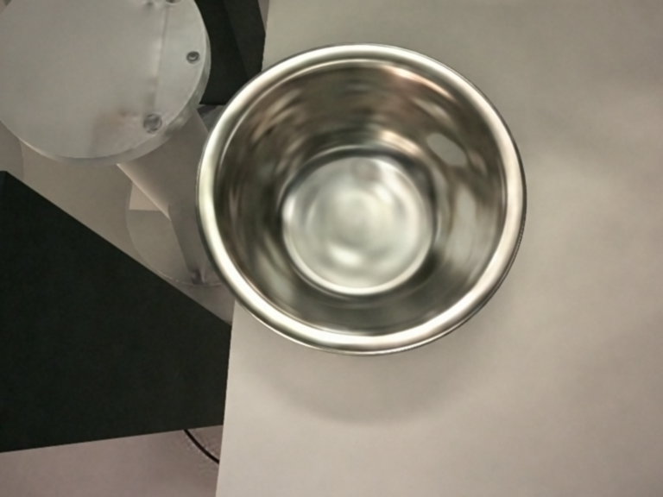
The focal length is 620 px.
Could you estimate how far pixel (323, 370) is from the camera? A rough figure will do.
The distance from the camera to pixel (323, 370) is 28 cm.
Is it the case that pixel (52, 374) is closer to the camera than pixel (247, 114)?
No.
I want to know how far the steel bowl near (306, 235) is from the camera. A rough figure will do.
The distance between the lens and the steel bowl near (306, 235) is 30 cm.
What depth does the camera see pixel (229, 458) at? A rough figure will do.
The z-distance from the camera to pixel (229, 458) is 27 cm.
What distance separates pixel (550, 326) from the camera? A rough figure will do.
Pixel (550, 326) appears at a camera distance of 28 cm.
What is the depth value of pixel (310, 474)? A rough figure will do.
Along the camera's viewing axis, pixel (310, 474) is 27 cm out.
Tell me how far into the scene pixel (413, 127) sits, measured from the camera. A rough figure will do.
Pixel (413, 127) has a depth from the camera of 29 cm.
